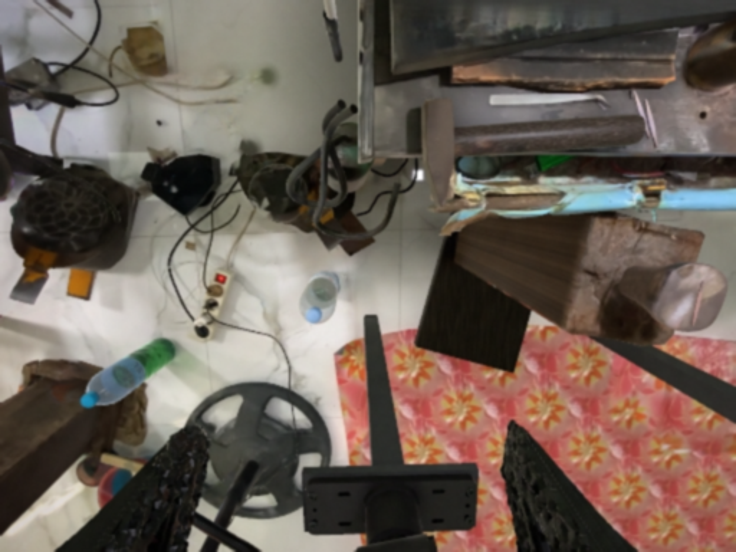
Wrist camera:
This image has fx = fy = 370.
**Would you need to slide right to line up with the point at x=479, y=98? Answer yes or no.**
yes

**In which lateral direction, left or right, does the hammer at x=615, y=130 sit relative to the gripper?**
Measured against the claw, the hammer lies right.

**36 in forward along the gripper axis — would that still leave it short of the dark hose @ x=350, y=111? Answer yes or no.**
no

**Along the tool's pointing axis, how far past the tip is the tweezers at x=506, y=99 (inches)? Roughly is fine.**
The approach-axis offset between the TCP and the tweezers is 14 in.

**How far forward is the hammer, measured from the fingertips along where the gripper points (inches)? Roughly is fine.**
The forward offset of the hammer from the gripper's fingertips along the gripper's pointing direction is 12 in.

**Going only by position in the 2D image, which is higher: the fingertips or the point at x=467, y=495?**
The fingertips are higher in the 2D image.

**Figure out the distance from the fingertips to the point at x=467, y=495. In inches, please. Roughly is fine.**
Straight-line range from the fingertips to the point at x=467, y=495: 16 in.

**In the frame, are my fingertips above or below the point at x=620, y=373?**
In the frame, the fingertips are below the point at x=620, y=373.

